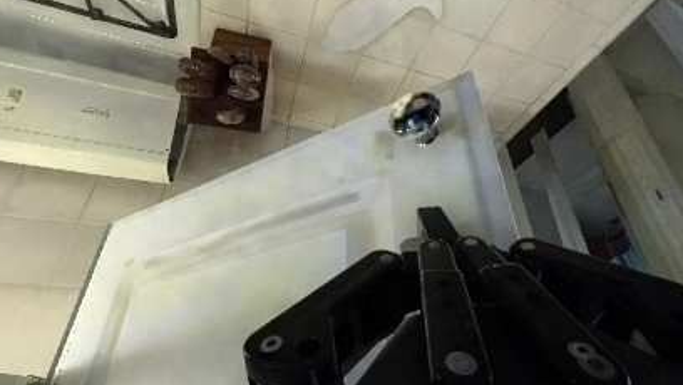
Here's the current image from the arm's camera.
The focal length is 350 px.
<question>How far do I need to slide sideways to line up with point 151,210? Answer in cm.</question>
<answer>The left/right displacement of point 151,210 relative to the tool tip is 23.3 centimetres to the left.</answer>
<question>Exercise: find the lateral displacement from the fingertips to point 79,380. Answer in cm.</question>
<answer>The TCP must translate sideways to align with point 79,380, by 24.6 centimetres to the left.</answer>
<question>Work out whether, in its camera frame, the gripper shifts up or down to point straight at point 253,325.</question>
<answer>As shown by the wrist cam, the gripper reaches point 253,325 in aim by moving down.</answer>
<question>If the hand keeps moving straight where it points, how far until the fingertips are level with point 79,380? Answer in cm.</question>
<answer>Along the tool axis, point 79,380 sits beyond the tool tip by 5.4 centimetres.</answer>
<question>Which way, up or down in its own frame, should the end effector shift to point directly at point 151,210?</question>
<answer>In the end effector's frame, pointing straight at point 151,210 requires the gripper to move down.</answer>
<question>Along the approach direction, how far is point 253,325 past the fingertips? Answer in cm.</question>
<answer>In the gripper's forward direction, the gap from the tips to point 253,325 measures 1.6 centimetres.</answer>
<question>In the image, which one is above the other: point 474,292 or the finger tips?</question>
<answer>The finger tips appear above point 474,292 in the image.</answer>
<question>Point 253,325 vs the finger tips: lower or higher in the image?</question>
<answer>Point 253,325 is lower in the image.</answer>
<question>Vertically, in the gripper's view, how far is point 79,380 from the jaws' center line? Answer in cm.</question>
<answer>In the gripper's frame, point 79,380 sits relative to its pointing line, up or down, at 14.8 centimetres down.</answer>
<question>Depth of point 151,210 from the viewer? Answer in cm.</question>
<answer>The z-distance from the camera to point 151,210 is 33.8 centimetres.</answer>
